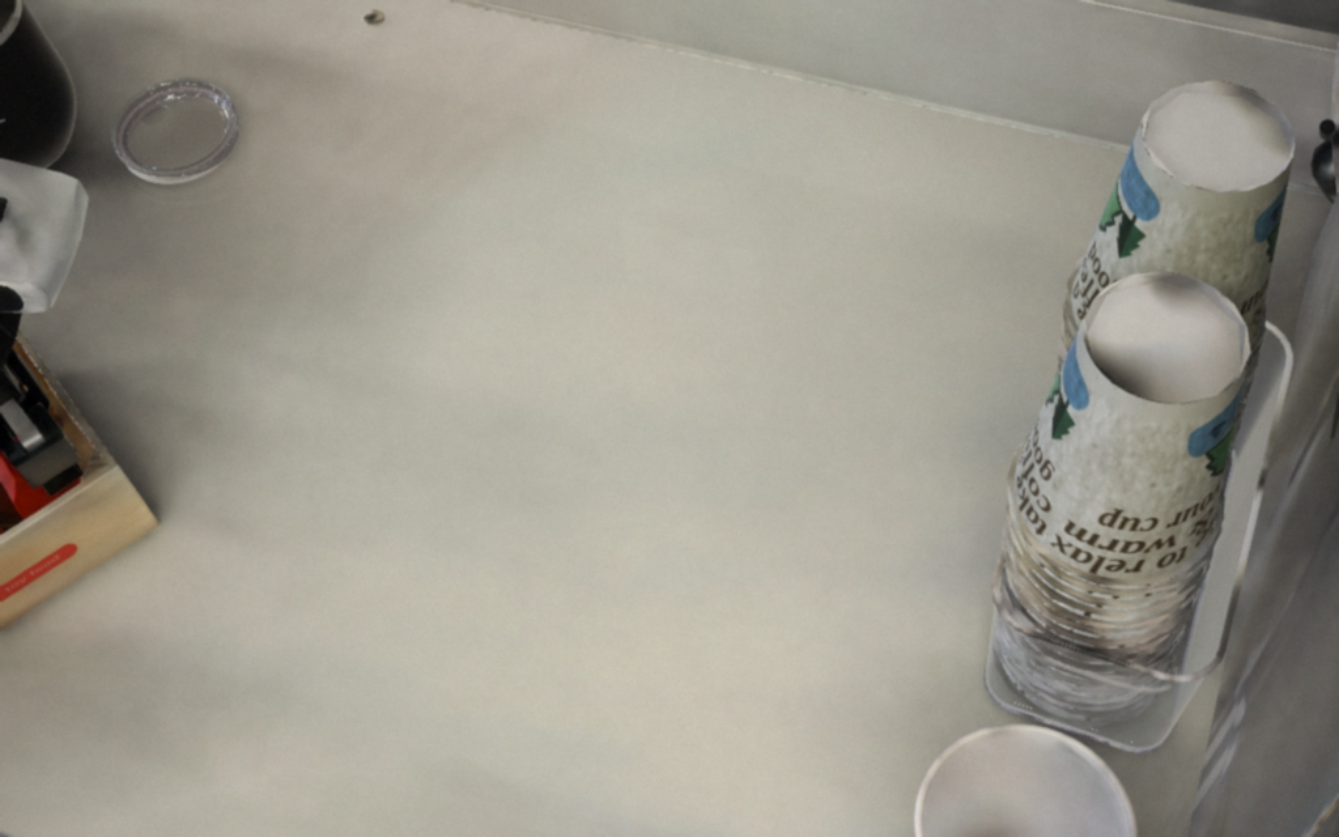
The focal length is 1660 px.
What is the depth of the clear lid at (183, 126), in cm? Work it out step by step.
Real size: about 7.8 cm
Endpoints: (120, 158), (232, 102)
Size in the image = sqrt((232 - 120)^2 + (158 - 102)^2) = 125 px
Depth = focal length * real size / size in the image = 1660 * 7.8 / 125 = 103.6 cm
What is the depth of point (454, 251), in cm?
99.7
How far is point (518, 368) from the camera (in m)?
0.95
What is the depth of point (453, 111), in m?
1.06
